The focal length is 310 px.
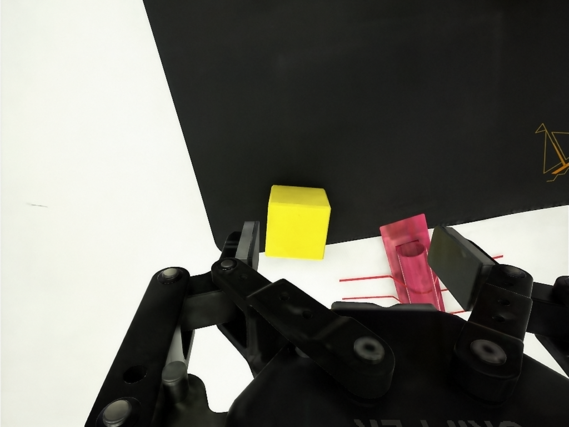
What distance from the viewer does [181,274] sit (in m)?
0.103

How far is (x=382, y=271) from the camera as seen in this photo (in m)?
0.330

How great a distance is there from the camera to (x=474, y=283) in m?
0.122

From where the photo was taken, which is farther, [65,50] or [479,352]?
[65,50]

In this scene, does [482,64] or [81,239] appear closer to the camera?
[482,64]

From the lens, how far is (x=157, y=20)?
24.3cm

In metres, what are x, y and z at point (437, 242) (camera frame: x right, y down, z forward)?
(0.072, 0.014, 0.149)

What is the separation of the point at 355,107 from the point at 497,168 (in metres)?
0.143

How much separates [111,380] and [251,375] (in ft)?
1.187

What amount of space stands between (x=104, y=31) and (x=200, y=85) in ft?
0.271

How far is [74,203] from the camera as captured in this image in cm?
30.5

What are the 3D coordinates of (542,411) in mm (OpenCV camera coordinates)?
(53, 40, 64)

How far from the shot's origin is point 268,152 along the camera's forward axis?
28.1cm

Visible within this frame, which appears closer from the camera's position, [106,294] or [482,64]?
[482,64]

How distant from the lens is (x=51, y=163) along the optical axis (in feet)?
0.952

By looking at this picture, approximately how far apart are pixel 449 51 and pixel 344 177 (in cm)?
12.7

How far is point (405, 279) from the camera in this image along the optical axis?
0.310m
